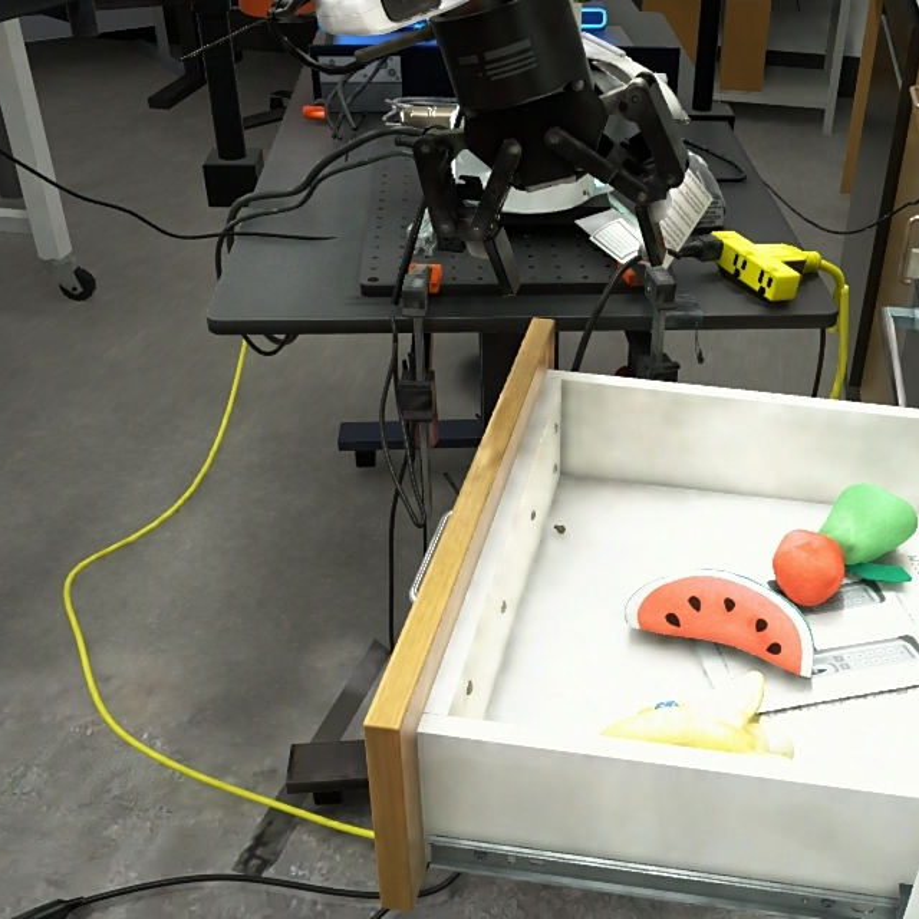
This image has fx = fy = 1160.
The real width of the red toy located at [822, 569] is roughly 51 mm.
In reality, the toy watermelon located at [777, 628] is 47 mm wide.
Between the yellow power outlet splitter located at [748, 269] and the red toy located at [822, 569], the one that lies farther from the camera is the yellow power outlet splitter.
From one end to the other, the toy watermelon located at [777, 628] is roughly 121 mm.
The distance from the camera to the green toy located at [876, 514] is 860 mm.
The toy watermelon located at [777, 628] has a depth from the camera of 768 mm.
